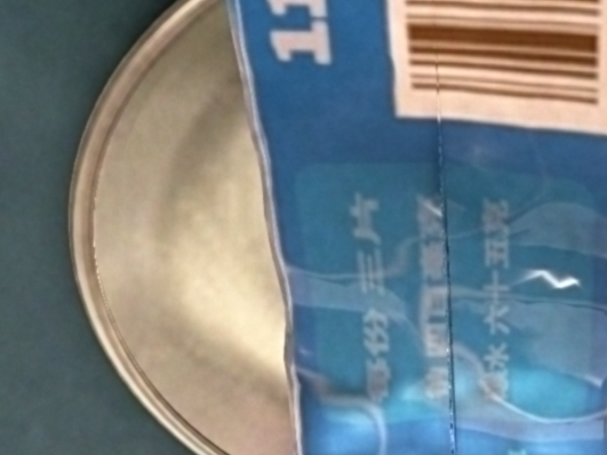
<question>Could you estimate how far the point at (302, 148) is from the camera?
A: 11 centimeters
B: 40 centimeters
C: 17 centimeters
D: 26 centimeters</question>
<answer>C</answer>
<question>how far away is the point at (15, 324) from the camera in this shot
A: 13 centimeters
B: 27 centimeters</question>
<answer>B</answer>
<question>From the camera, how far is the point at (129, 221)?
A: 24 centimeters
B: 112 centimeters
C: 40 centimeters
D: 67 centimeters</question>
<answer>A</answer>
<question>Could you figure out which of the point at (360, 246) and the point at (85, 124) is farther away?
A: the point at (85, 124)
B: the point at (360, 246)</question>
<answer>A</answer>
